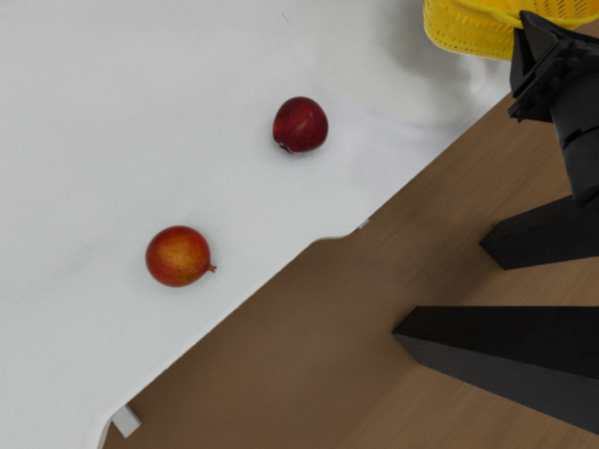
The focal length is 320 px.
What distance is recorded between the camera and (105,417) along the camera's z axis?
362mm

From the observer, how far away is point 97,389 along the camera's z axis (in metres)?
0.37

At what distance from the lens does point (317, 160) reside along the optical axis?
45.9cm

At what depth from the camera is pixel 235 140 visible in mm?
457

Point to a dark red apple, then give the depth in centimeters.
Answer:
(295, 118), 40.2 centimeters

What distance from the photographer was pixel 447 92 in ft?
1.66

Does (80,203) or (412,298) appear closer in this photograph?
(80,203)

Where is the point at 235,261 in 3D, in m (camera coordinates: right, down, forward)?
(-0.082, 0.048, 0.416)

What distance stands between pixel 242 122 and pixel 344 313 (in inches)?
34.60

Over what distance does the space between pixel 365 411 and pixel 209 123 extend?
1061 millimetres

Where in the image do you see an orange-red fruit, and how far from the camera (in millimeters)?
[169, 265], 342 millimeters

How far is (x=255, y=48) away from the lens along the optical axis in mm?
497

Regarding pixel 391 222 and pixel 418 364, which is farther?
pixel 391 222

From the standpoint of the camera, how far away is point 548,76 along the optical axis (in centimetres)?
28.6

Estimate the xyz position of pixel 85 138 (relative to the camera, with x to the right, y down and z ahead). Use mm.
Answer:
(-291, -117, 440)

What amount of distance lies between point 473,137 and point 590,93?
4.122 ft

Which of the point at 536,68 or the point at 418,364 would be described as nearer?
the point at 536,68

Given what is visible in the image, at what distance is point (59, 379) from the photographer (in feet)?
1.21

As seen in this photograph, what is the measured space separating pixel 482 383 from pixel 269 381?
645 millimetres
